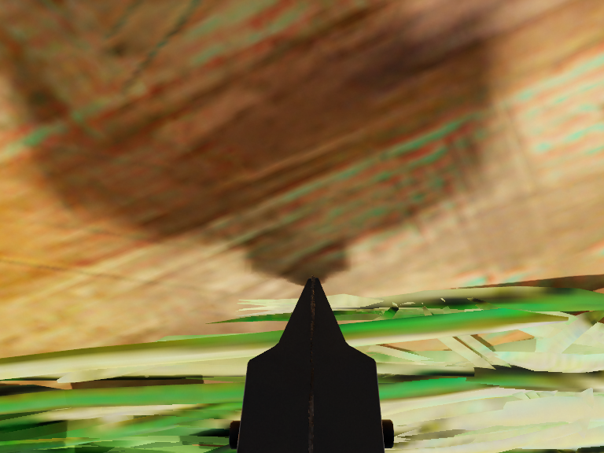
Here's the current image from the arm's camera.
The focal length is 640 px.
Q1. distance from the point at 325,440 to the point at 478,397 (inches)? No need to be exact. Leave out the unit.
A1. 3

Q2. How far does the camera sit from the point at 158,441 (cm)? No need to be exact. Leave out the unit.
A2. 19

